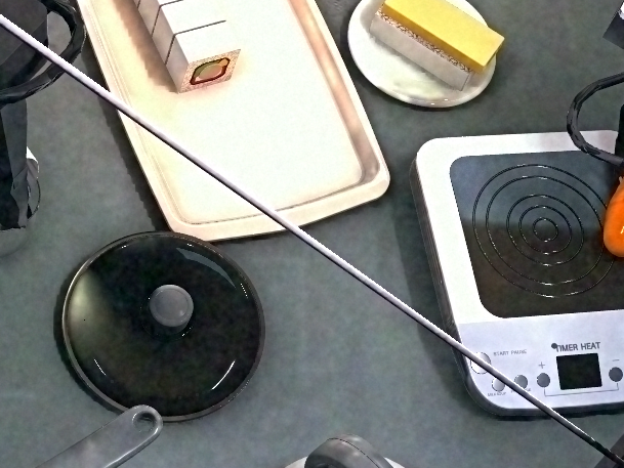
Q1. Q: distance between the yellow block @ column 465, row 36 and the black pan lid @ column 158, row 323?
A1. About 0.30 m

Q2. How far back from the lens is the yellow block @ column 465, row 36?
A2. About 1.39 m

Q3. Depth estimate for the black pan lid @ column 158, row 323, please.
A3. About 1.24 m

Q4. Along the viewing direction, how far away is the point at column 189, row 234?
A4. About 1.30 m

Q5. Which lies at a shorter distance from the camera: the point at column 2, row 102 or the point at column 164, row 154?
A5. The point at column 2, row 102

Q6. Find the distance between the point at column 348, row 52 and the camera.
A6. About 1.41 m

